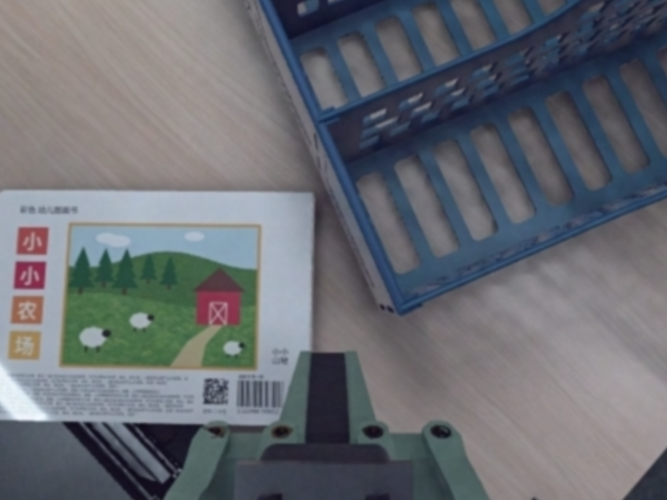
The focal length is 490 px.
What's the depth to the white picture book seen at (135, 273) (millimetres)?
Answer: 267 millimetres
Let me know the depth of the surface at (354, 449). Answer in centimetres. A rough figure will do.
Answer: 9 centimetres
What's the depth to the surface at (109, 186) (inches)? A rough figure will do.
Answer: 11 inches
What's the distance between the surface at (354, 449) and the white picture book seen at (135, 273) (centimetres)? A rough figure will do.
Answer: 21 centimetres
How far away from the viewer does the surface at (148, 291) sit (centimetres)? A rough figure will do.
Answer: 27 centimetres
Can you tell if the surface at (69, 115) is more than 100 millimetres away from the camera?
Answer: Yes
